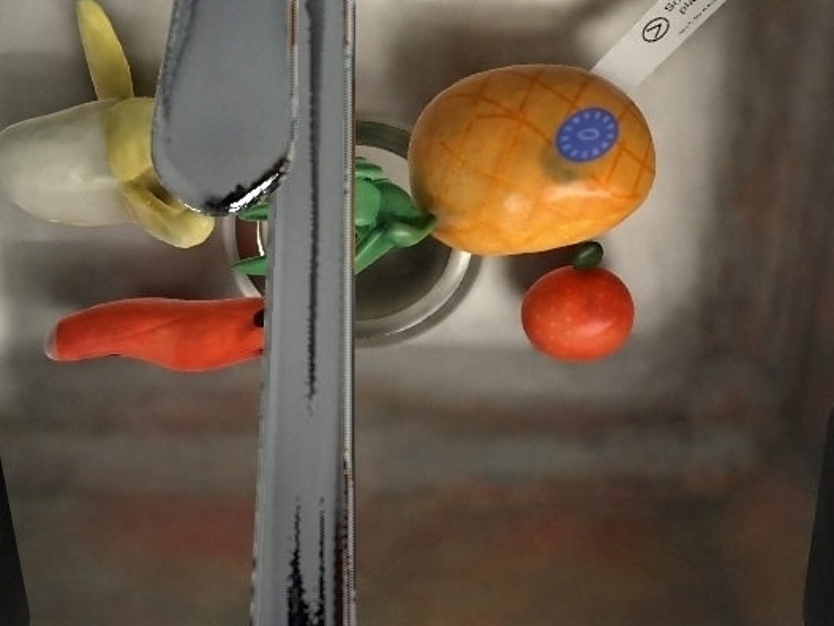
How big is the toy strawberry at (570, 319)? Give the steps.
True span ≈ 4.8 cm
Edges: (536, 347), (620, 279)
Apparent span = √((620 - 536)² + (347 - 279)²) = 108 px
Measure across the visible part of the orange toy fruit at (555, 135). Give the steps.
True span ≈ 7.5 cm
Edges: (520, 64), (603, 232)
Apparent span = √((603 - 520)² + (232 - 64)²) = 187 px
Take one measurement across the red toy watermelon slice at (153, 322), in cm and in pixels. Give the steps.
True span ≈ 3.0 cm
Edges: (153, 297), (154, 363)
Apparent span = √((154 - 153)² + (363 - 297)²) = 66 px
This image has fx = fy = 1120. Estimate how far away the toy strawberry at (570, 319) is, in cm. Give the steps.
Depth = focal length · true span / apparent span = 1120 · 4.8 / 108 = 49.8 cm
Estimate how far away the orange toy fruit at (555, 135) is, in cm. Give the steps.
Depth = focal length · true span / apparent span = 1120 · 7.5 / 187 = 44.9 cm
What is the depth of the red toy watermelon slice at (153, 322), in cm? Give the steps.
Depth = focal length · true span / apparent span = 1120 · 3.0 / 66 = 50.9 cm
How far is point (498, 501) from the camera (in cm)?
52.7
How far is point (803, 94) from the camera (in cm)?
48.5
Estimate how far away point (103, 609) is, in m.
0.45
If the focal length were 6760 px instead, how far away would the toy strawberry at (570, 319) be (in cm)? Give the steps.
Depth = focal length · true span / apparent span = 6760 · 4.8 / 108 = 300.4 cm
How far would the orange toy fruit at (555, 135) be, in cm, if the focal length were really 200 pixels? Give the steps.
Depth = focal length · true span / apparent span = 200 · 7.5 / 187 = 8.0 cm
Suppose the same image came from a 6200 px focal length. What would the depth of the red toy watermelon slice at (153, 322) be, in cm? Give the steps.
Depth = focal length · true span / apparent span = 6200 · 3.0 / 66 = 281.8 cm
